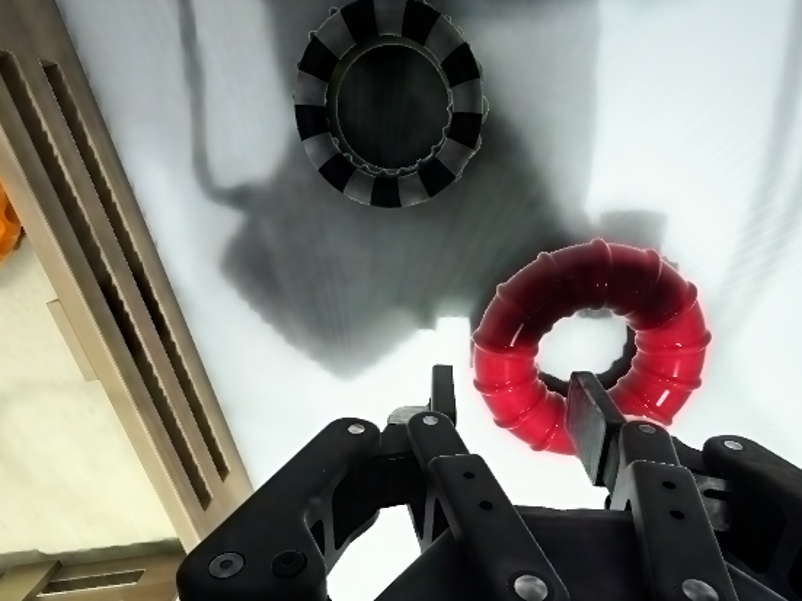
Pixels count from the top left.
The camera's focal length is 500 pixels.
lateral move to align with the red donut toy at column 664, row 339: 0.063m to the right
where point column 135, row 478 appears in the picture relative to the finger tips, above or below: below
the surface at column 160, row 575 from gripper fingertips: 0.214m
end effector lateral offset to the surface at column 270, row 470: 0.109m to the left
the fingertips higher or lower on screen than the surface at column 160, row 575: higher
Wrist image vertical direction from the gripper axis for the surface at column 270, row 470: down
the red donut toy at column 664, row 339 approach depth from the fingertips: 0.026m
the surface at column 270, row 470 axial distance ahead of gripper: 0.053m
